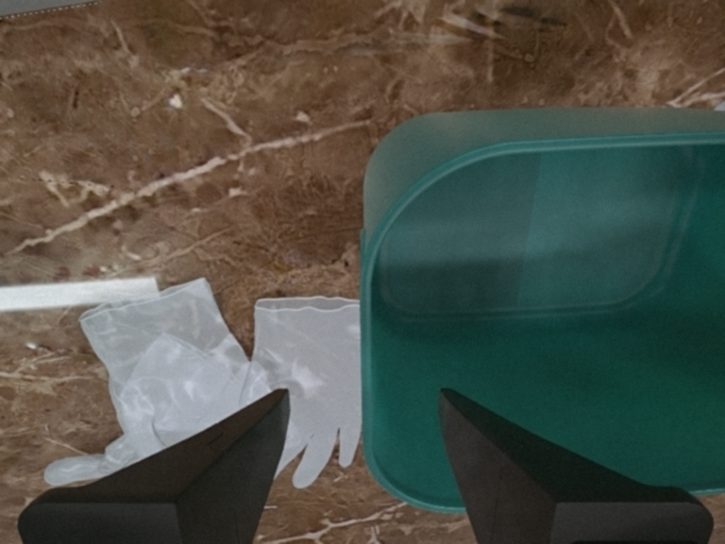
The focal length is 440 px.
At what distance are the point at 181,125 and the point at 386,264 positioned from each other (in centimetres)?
17.0

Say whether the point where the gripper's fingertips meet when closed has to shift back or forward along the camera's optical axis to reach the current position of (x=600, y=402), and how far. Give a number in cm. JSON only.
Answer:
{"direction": "forward", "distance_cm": 10.6}

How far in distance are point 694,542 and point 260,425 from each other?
95 mm

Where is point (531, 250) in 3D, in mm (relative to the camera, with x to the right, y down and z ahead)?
(118, -15, 304)

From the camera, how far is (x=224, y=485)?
96 millimetres

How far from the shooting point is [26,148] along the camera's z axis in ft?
0.98

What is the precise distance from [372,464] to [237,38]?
26.3 centimetres

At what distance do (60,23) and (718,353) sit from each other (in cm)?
45.6

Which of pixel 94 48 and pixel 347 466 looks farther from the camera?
pixel 347 466

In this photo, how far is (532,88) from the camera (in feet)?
1.00

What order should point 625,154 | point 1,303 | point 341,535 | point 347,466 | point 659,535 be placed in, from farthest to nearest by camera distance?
1. point 341,535
2. point 347,466
3. point 1,303
4. point 625,154
5. point 659,535

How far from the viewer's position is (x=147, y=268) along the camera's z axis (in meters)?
0.34

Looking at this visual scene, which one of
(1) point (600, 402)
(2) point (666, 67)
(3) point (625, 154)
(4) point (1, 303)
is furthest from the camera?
(4) point (1, 303)

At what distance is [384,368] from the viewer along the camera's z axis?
0.26 meters

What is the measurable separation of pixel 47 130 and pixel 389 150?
24.4 centimetres

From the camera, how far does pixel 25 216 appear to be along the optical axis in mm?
320

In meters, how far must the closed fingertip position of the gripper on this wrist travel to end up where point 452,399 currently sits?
0.03

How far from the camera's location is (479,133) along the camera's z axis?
0.16 meters

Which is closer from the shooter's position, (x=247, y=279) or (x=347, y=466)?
(x=247, y=279)

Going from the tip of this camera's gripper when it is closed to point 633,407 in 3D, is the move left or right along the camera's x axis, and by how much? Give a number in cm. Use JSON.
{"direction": "right", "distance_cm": 15.6}

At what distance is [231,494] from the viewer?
0.10 m

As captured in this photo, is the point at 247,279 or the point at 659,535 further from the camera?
the point at 247,279

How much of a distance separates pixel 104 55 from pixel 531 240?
0.30 m

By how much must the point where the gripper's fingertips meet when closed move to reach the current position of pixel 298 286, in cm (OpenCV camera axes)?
(-5.3, -3.1, 20.9)

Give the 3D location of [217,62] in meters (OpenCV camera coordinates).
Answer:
(-0.094, -0.136, 0.285)

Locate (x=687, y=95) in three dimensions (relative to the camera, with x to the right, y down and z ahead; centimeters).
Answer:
(23.3, -12.6, 31.4)

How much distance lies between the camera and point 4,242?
32.7cm
